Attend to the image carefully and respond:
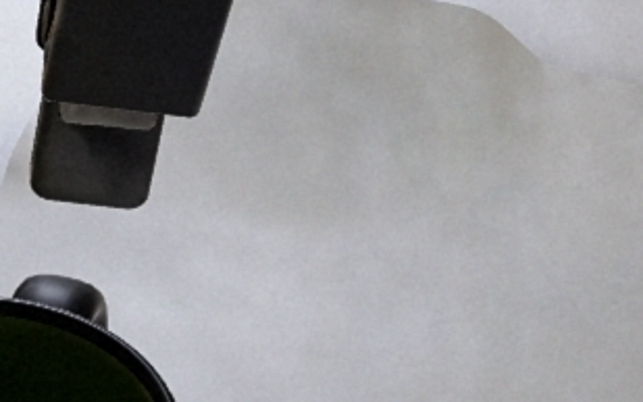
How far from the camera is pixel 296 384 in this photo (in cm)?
96.3

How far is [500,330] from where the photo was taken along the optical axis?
0.975 meters

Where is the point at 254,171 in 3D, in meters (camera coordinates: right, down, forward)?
(-0.019, -0.008, 1.020)

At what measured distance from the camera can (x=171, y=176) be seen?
101.6 cm

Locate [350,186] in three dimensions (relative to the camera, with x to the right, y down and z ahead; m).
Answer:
(0.008, -0.004, 1.016)

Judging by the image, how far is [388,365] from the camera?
0.967 meters

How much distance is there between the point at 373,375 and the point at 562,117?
0.392 feet

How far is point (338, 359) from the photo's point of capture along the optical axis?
97.0cm

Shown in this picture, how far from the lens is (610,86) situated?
3.473 ft

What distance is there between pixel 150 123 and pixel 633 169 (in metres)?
0.408

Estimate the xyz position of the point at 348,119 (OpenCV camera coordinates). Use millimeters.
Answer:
(8, -23, 1030)

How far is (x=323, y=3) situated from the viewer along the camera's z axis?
1052 millimetres

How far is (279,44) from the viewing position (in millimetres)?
1046

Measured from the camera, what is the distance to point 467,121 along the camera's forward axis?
102.9 cm
